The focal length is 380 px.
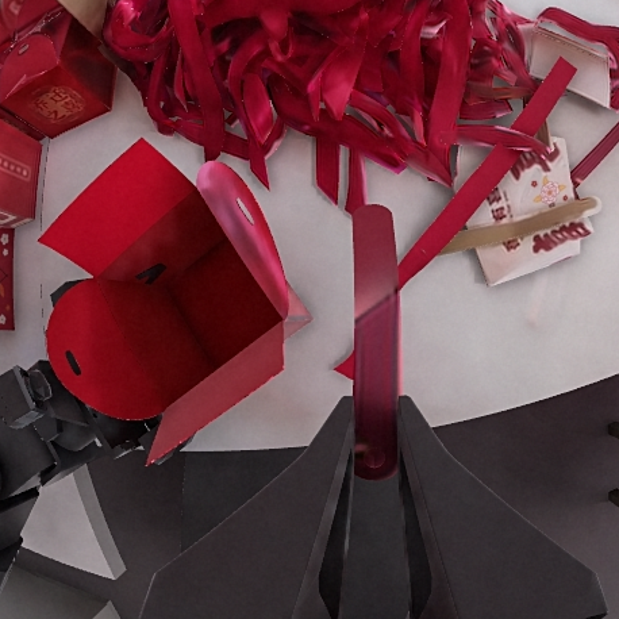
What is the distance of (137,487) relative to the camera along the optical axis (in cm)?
114.1

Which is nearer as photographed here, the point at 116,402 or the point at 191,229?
the point at 116,402

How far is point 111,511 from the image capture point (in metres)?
1.167

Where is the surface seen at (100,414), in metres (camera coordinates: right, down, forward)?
(-0.148, 0.077, 0.234)

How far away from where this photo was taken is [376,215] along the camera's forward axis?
5.24 inches

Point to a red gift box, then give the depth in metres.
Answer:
[173,338], 0.267 metres

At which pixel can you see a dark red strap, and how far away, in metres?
[376,243], 0.129 metres

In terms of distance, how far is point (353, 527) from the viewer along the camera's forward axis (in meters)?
0.774

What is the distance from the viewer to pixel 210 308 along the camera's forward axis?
0.296 metres

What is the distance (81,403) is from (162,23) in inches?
11.13

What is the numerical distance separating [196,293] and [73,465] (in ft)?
0.575

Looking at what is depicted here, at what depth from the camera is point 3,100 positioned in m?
0.246

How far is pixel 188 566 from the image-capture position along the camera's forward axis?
0.042 meters

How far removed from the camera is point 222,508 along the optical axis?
82.7 centimetres

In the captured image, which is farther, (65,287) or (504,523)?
(65,287)

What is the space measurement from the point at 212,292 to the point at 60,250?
130 millimetres

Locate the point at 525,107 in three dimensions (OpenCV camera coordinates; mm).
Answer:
(170, -159, 234)

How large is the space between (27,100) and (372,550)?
3.284 ft

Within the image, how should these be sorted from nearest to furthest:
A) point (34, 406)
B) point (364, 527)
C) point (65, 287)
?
point (34, 406) < point (65, 287) < point (364, 527)
